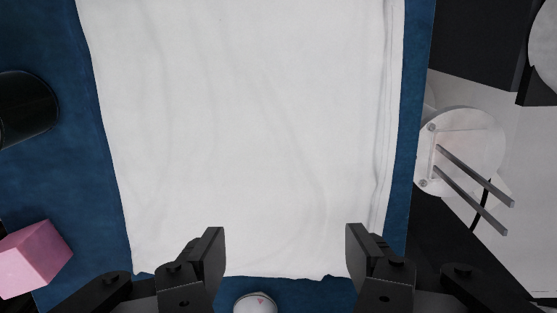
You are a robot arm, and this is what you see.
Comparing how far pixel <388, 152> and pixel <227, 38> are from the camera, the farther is pixel <388, 152>.
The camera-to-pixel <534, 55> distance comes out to 14.8 in.
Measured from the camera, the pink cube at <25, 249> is 16.8 in away.
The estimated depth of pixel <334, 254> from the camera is 19.3 in.
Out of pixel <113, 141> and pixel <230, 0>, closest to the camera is pixel <230, 0>.
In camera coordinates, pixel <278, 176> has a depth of 17.4 in.
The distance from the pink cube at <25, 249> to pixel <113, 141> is 7.3 in.
